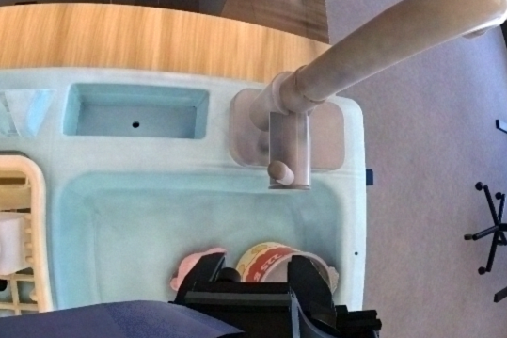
the surface at <50, 170> in-plane TCP correction: 13 cm to the left, 6 cm up.
TCP lateral offset to the surface at <9, 202>: 17 cm to the left.
end effector line-up move for the surface at <288, 98>: 2 cm to the right, 9 cm up.
gripper advance needed to reach the surface at <50, 170>: 1 cm.
Aim at the surface at <9, 202> image vertical direction: Up.
